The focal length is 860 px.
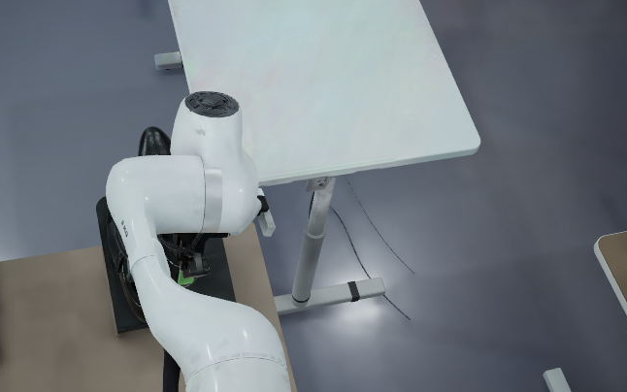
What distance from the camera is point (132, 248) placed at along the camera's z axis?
3.198ft

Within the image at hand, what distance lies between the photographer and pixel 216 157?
104.1 cm

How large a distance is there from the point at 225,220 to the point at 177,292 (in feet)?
0.465

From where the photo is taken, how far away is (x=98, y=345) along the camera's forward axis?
1534 mm

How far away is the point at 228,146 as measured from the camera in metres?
1.053

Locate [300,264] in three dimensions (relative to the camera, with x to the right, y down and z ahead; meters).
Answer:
(-0.036, 0.190, 2.375)

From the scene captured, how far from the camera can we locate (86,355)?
59.91 inches

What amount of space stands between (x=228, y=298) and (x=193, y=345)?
649 mm

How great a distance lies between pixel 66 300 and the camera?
1.576 m

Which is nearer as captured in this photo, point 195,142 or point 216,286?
point 195,142

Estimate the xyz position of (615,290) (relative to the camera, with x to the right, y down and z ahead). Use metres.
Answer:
(0.653, 0.204, 1.839)

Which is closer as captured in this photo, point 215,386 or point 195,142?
point 215,386

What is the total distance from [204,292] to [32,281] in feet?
1.079

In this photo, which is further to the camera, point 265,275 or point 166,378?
point 265,275

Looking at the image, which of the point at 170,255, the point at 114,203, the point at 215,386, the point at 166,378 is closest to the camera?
the point at 215,386

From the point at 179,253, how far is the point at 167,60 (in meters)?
1.899

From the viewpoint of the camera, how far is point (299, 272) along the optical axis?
7.901 feet

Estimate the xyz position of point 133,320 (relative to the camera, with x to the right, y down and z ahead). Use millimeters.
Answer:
(-315, 218, 1499)

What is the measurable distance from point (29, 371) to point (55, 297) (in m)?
0.146

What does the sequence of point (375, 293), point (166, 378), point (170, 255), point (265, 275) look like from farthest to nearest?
point (375, 293) → point (265, 275) → point (170, 255) → point (166, 378)

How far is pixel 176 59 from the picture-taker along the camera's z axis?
305.6cm

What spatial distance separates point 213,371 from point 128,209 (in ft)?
0.768

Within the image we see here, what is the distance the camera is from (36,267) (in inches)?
63.22
